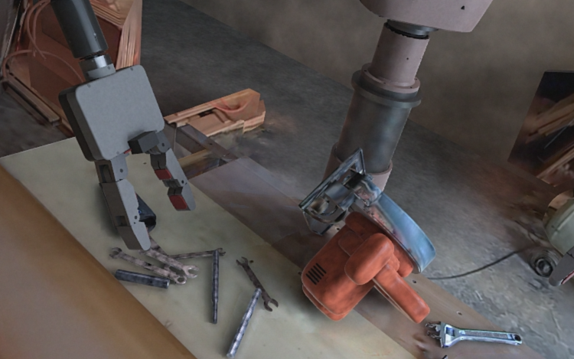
Which one is closer to the lens, the surface at (x=387, y=172) or the silver adjustable wrench near (x=451, y=334), in this image? Answer in JSON.
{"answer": "silver adjustable wrench near (x=451, y=334)"}
the depth at the steel rod near (x=252, y=302) in mm? Answer in JSON.
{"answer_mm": 812}
Let me know the depth of the orange circular saw near (x=366, y=256). (in mm) Answer in JSON.
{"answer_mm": 692}
Between the larger silver open-end wrench near (x=151, y=253) and the surface at (x=394, y=67), which is nearer the lens? Answer in JSON.
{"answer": "larger silver open-end wrench near (x=151, y=253)"}
Of the surface at (x=360, y=153) and the surface at (x=59, y=125), is the latter farther from the camera? Answer in JSON.
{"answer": true}
Can you see whether the surface at (x=269, y=307) or the surface at (x=109, y=27) is farther from the camera? Answer in JSON.
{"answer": "surface at (x=109, y=27)"}
does the camera sit more than 360mm from the surface at (x=385, y=10)
Answer in JSON.
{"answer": true}
